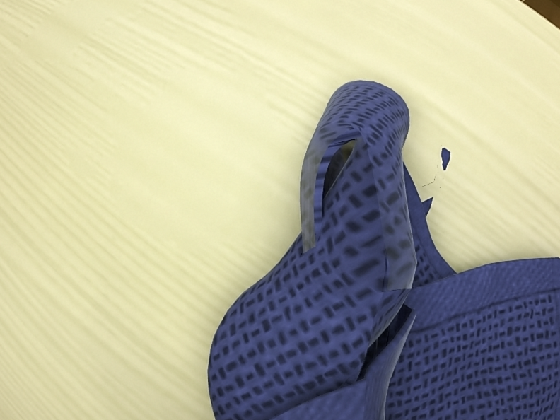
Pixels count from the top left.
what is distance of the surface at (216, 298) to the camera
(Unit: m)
Measured from the camera, the surface at (216, 298) is 0.143 m away.
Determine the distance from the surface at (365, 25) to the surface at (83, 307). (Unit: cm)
Measured point to point, the surface at (365, 25) and the surface at (83, 307) are 18.0 cm apart.
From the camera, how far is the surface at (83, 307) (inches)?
The surface at (83, 307) is at a depth of 5.7 in.
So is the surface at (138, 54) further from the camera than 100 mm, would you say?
Yes
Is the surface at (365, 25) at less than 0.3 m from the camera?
Yes
